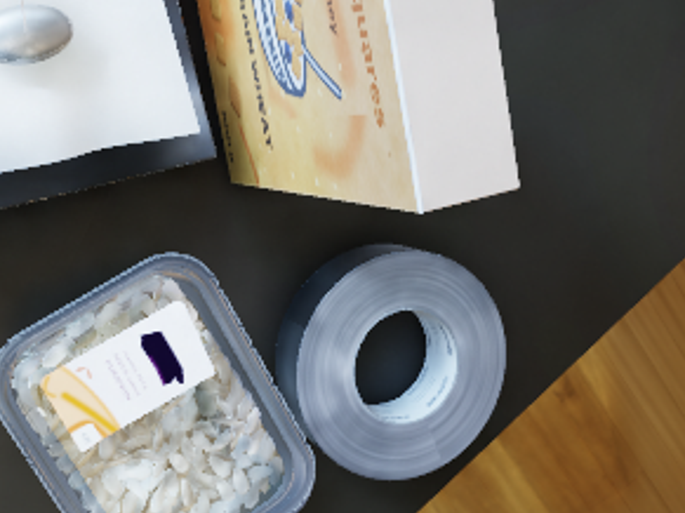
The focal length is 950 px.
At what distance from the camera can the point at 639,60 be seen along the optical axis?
742 mm

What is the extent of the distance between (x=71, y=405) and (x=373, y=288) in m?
0.200

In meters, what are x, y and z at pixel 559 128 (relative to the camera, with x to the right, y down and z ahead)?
(0.168, -0.099, 0.722)

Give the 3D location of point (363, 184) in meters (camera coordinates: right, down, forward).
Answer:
(0.010, -0.032, 0.416)

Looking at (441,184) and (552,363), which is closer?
(441,184)

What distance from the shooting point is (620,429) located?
169.8 cm

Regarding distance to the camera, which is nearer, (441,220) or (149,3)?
(149,3)

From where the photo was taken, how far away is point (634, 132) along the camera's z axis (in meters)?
0.749

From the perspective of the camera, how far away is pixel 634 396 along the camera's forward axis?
1.702 m

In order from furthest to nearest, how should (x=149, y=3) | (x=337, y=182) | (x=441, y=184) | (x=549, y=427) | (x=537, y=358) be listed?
(x=549, y=427)
(x=537, y=358)
(x=149, y=3)
(x=337, y=182)
(x=441, y=184)

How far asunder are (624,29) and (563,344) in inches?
10.00

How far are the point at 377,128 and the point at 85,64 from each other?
206 millimetres

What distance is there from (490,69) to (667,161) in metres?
0.443

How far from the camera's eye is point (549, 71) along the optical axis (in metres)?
0.713

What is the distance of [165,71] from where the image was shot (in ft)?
1.700

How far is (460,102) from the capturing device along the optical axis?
0.369 metres

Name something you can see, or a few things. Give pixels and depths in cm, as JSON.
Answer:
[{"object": "metal napkin weight", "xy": [29, 48], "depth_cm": 48.4}]

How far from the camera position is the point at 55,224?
0.595 metres
